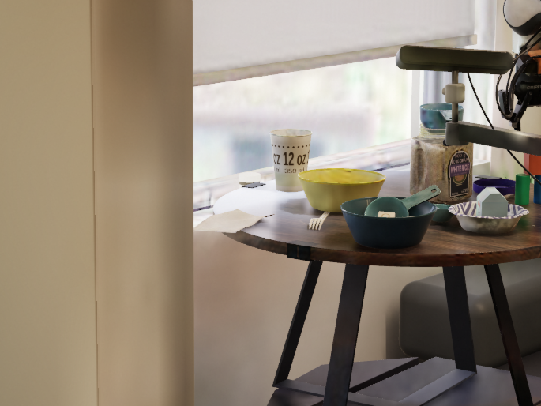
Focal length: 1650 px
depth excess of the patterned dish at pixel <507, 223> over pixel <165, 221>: 1.60 metres.
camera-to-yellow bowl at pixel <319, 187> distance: 3.23 metres.
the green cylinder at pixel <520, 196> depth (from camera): 3.33 metres.
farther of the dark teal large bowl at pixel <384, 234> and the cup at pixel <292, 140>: The cup.
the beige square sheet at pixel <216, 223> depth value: 3.17 metres.
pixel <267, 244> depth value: 3.05 metres.
